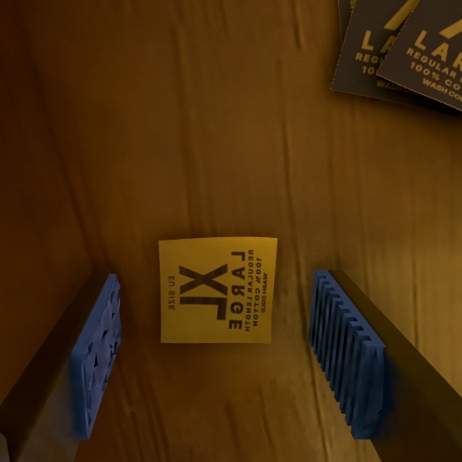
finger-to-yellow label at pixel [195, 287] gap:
1.3 centimeters
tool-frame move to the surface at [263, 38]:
right by 1.3 centimeters, then up by 7.8 centimeters, then forward by 1.3 centimeters
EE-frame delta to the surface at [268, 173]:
right by 1.6 centimeters, then up by 3.9 centimeters, then forward by 1.3 centimeters
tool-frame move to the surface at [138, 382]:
left by 2.7 centimeters, then down by 3.8 centimeters, then forward by 1.3 centimeters
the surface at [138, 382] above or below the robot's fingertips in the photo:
below
